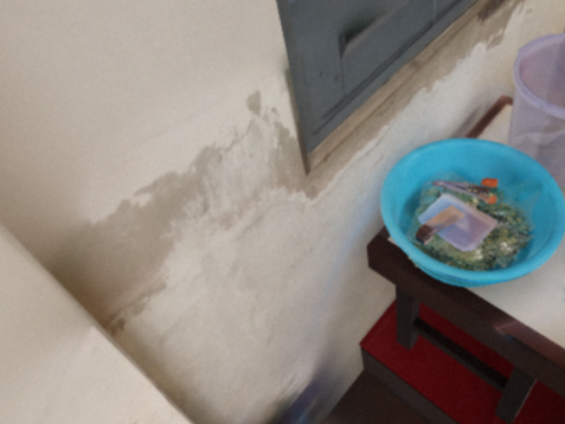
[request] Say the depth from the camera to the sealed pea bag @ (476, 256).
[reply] 72.9 cm
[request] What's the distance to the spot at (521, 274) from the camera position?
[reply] 67.0 cm
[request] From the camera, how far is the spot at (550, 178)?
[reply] 73.9 cm
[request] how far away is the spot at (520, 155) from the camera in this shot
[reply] 77.2 cm
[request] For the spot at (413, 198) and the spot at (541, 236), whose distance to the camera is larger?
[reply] The spot at (413, 198)
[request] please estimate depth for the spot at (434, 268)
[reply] 68.9 cm
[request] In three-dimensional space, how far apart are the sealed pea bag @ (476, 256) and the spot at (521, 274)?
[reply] 7.1 cm
